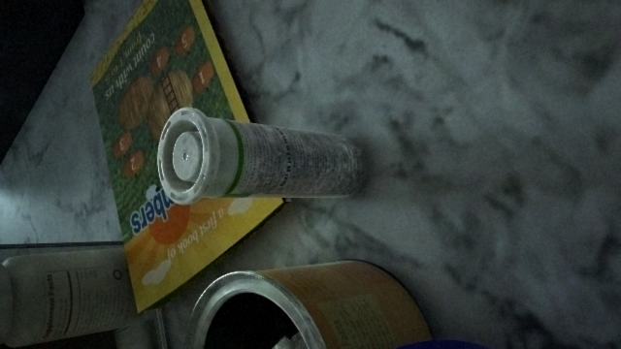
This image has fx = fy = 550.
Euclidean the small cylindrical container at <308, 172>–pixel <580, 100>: 10.0 centimeters.
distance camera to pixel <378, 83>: 24.0 centimeters.
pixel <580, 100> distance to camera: 18.1 centimeters.
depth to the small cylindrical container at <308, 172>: 21.6 centimeters.
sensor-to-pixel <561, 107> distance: 18.5 centimeters.
